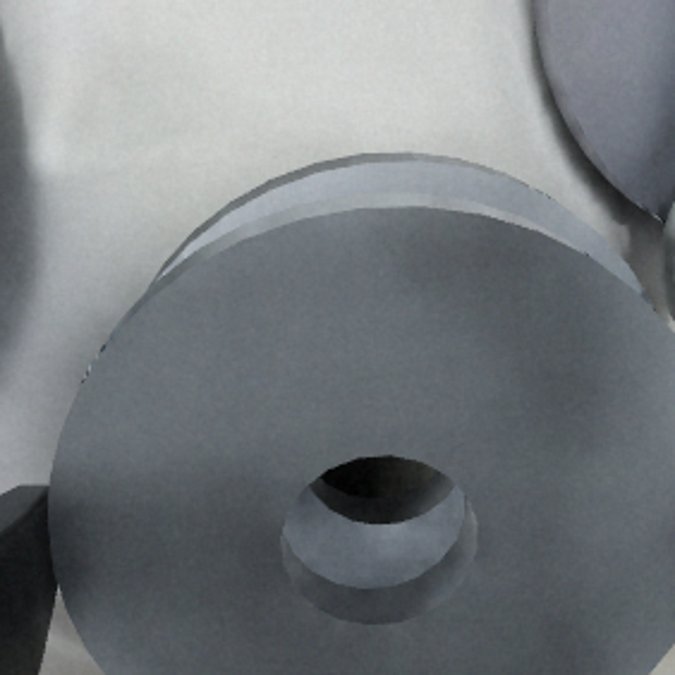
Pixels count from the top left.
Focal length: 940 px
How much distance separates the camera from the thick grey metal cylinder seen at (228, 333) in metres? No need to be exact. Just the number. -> 0.09
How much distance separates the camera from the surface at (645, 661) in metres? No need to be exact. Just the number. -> 0.11
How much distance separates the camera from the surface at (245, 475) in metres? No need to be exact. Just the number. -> 0.10
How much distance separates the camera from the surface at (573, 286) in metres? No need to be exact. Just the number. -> 0.10
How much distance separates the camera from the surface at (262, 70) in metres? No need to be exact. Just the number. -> 0.12
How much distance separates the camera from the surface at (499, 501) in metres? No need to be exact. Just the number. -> 0.10
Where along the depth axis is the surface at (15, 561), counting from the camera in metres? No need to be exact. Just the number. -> 0.09
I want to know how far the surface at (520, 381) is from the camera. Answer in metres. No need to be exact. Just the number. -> 0.10
